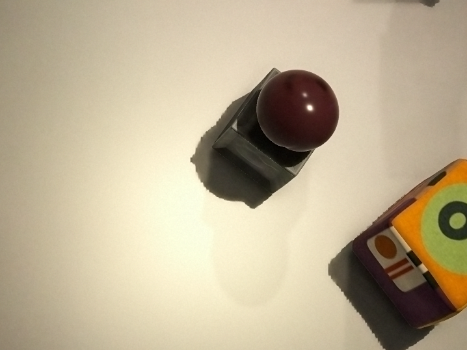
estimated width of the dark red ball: 2.1 in.
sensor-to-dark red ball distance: 37.7 in.
